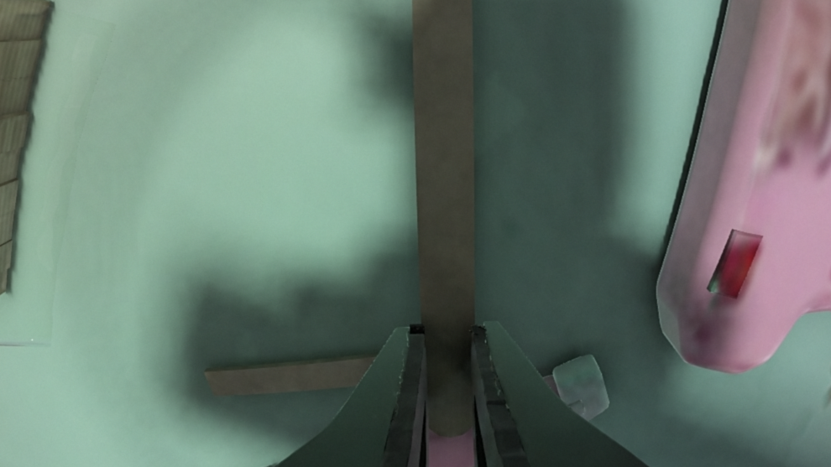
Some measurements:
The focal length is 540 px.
(1) So how far away from us is the pink hot glue gun at <769, 182> in this picture? No need to be exact.
Solution: Maybe 10 centimeters.
(2) The pink hot glue gun at <769, 182> — how much sideways and how much up or down to line up? No need to be exact.
Solution: I'd say 7 centimeters to the right and 3 centimeters up.
(3) Is the cut stick at <242, 376> still farther away than 1 centimeter along the line the tool tip is pointing? True or false?
Solution: true
